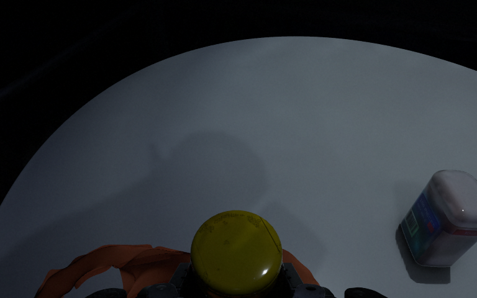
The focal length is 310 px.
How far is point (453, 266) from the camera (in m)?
0.34
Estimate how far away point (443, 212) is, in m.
0.29
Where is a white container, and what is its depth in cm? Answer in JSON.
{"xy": [439, 243], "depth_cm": 29.9}
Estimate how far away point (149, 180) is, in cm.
41.1
